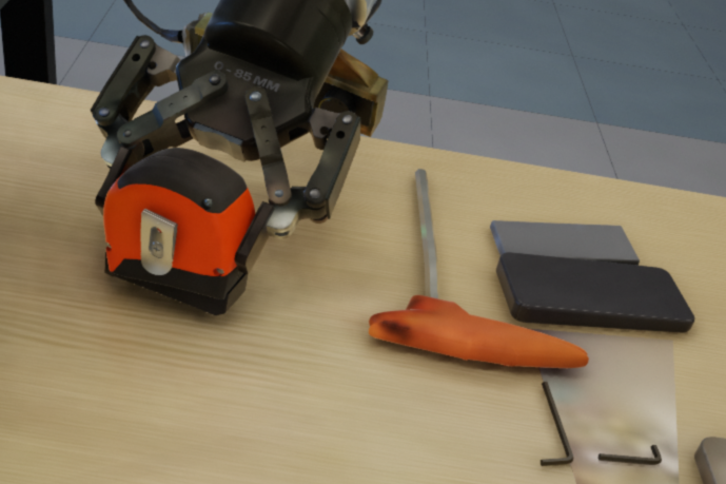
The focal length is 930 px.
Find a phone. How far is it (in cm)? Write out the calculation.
Position in the image: (661, 302)
Edges: (500, 285), (687, 303)
Size in pixels = sqrt((687 - 500)^2 + (303 - 285)^2) = 188 px
Real size ≈ 12.1 cm
Distance = focal length * real size / size in pixels = 930 * 12.1 / 188 = 59.9 cm
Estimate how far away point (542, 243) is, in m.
0.626
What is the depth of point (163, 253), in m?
0.504
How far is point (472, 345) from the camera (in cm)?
52.0
